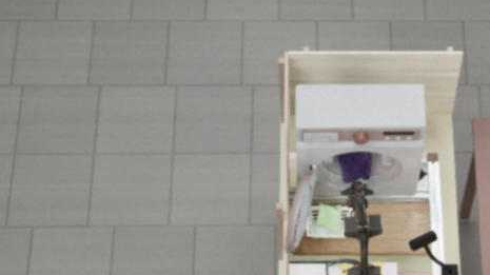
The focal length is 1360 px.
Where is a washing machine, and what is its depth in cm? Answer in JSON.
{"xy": [318, 107], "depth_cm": 393.6}
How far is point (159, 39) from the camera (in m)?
5.573
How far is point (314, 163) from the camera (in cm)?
407.7
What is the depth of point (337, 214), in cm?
419.1
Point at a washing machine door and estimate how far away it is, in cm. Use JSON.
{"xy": [291, 241], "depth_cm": 397.1}
